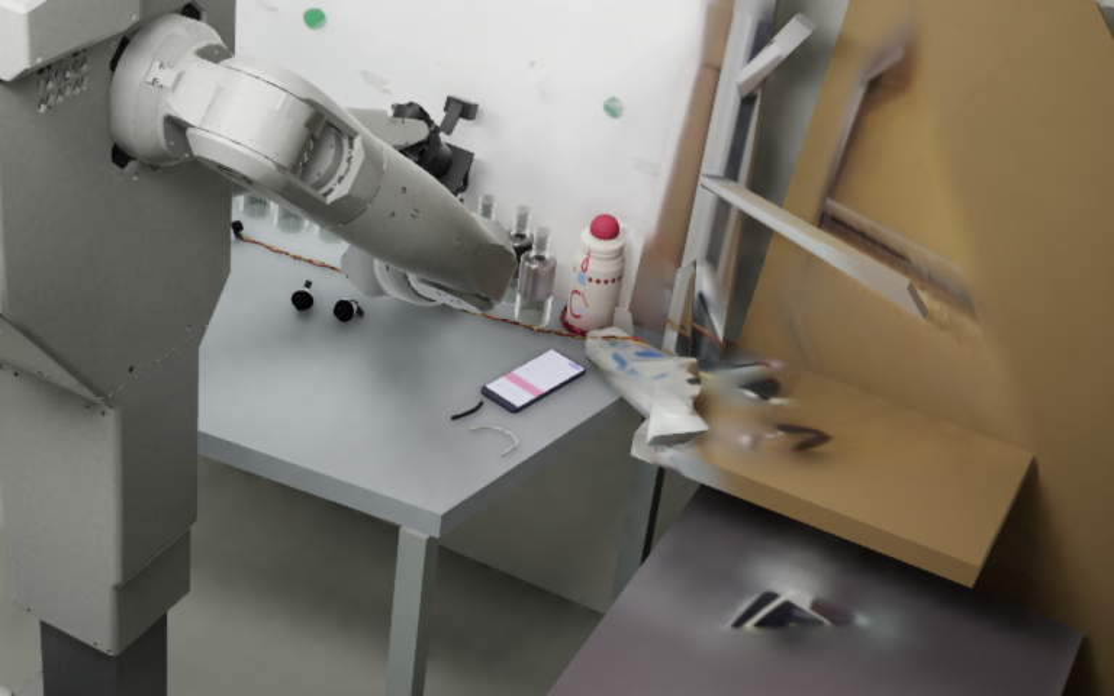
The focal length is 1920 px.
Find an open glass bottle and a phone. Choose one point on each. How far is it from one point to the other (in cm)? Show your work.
Open glass bottle: at (540, 270), depth ~ 279.5 cm
Phone: at (535, 384), depth ~ 272.5 cm
Difference in the image plane ~ 16.6 cm
Depth difference = 279.5 - 272.5 = 7.0 cm
Distance = sqrt(difference in the image plane**2 + depth difference**2) = sqrt(16.6**2 + 7.0**2) = 18.0 cm
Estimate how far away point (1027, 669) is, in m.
2.73
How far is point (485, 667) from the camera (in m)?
3.32
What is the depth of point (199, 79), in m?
1.91
